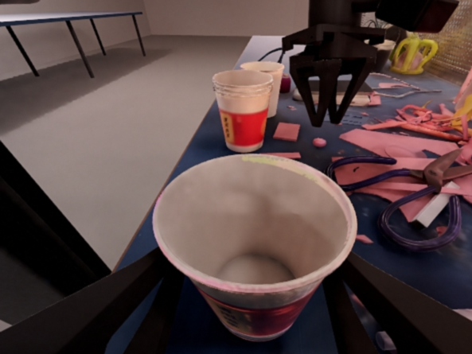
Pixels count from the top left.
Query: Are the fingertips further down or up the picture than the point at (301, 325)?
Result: up
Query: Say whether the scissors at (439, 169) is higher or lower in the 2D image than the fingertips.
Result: higher
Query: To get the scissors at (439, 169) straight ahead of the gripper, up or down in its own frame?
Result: down
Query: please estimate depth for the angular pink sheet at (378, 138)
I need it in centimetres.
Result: 32.6 cm
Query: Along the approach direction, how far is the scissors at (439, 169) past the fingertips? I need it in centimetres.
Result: 14.1 cm
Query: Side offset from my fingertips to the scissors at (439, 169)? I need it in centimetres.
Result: 21.1 cm right
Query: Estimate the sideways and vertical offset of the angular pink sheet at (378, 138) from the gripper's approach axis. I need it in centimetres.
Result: 18.7 cm right; 1.5 cm down
